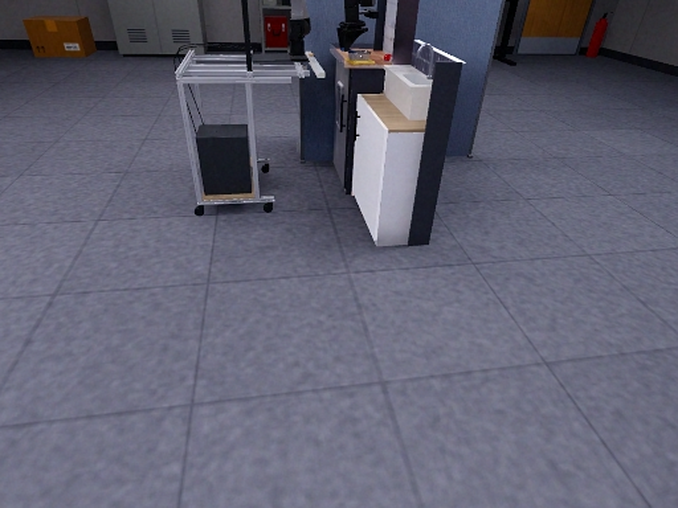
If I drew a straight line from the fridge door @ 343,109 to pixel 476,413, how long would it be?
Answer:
1.42m
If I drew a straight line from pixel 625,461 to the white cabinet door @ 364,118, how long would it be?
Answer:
1.39m
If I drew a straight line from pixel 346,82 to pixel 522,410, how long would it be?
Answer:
1.45m
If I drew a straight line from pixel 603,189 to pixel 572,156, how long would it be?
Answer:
0.47m
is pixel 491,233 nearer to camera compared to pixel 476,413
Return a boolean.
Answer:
False
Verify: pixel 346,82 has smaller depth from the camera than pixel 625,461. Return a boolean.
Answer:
False
